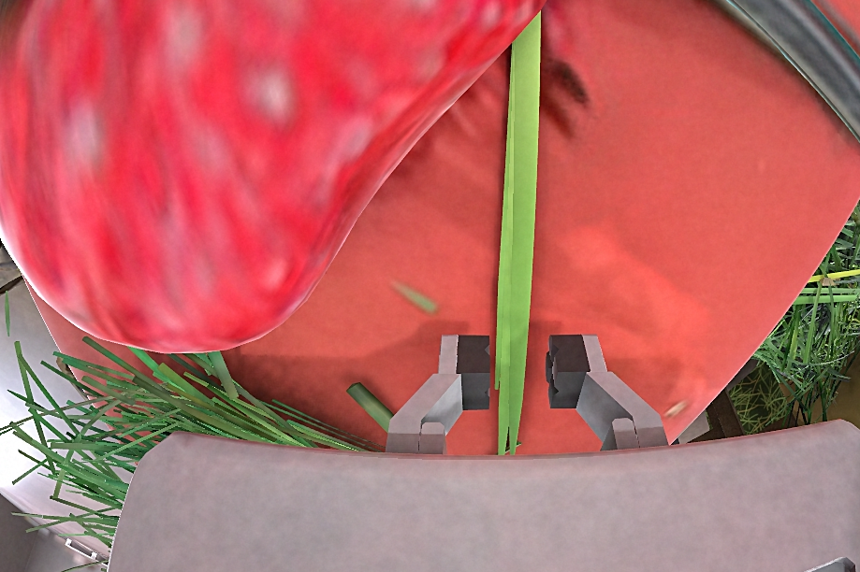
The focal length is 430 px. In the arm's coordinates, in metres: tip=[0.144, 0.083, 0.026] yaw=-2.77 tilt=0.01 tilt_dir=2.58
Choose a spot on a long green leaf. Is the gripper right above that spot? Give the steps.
Long green leaf: at (519, 187)
Where the gripper would land: (516, 324)
Gap right in the image ≈ -0.002 m
Gap up in the image ≈ 0.050 m
Image right, in the arm's axes = (cos(yaw), sin(yaw)) = (cos(-2.77), sin(-2.77)) = (-0.932, -0.363)
Image up, in the arm's axes = (-sin(yaw), cos(yaw)) = (0.363, -0.932)
Move = gap right · image right + gap up · image up = -0.002 · (-0.932, -0.363) + 0.050 · (0.363, -0.932) = (0.020, -0.046) m
Goal = tip + move = (0.144, 0.083) + (0.020, -0.046) = (0.164, 0.037) m
Distance to move = √(0.020² + (-0.046)²) = 0.050 m
Lined up (within 0.02 m)? 0.050 ≥ 0.02, so no
